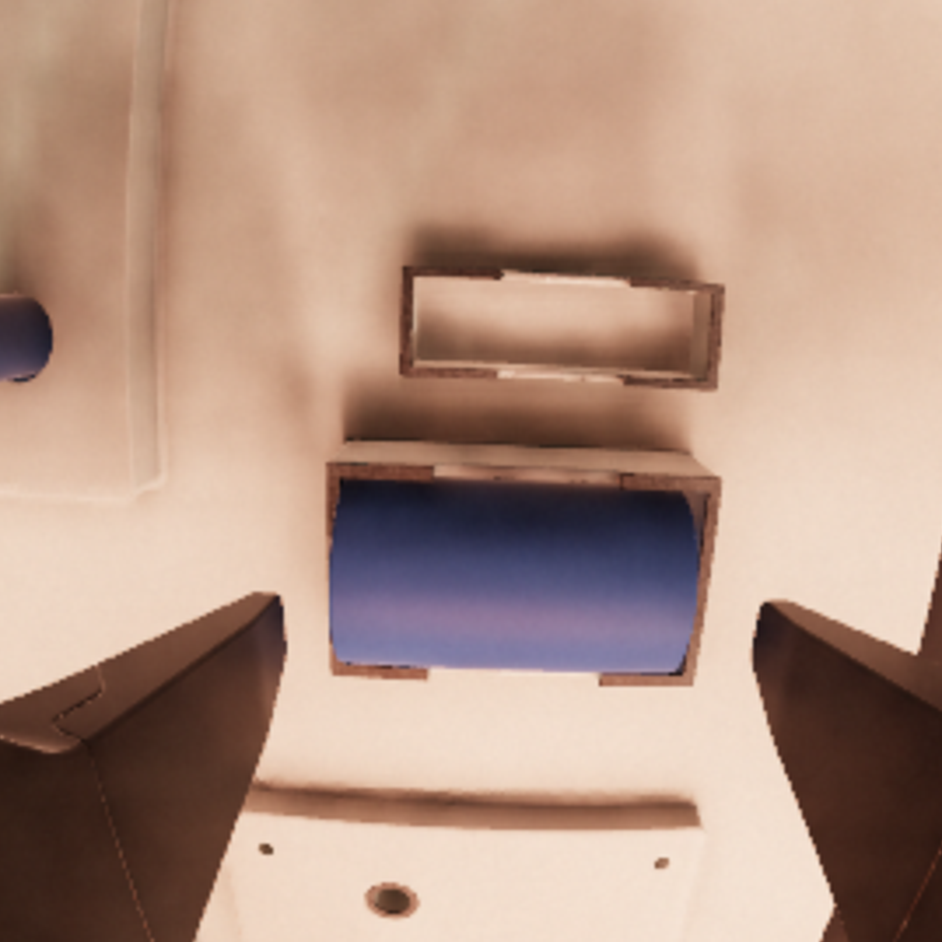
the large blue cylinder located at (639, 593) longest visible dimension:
2.2 inches
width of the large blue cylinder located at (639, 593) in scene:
1.2 inches
